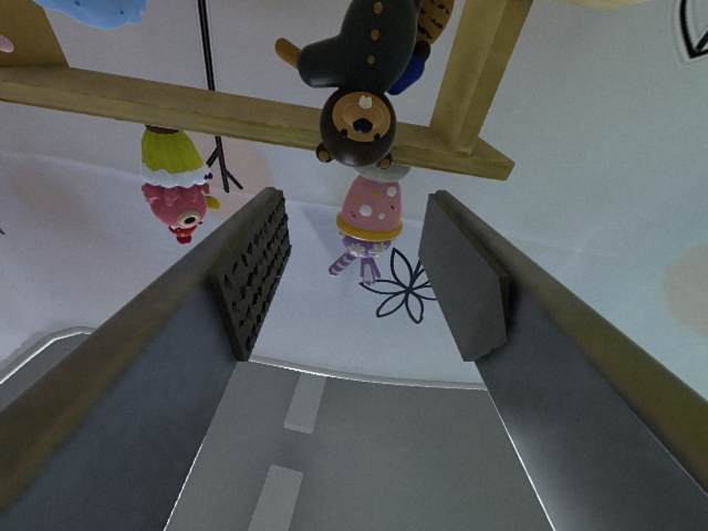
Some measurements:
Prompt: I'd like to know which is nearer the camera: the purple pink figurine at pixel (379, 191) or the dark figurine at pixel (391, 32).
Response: The dark figurine is nearer the lens.

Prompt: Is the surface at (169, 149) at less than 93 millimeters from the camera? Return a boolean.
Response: false

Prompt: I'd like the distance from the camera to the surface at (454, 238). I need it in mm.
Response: 64 millimeters or so.

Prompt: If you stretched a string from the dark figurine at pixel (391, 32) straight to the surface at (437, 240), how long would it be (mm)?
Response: Looks like 55 millimeters.

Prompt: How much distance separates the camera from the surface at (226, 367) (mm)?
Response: 51 millimeters.

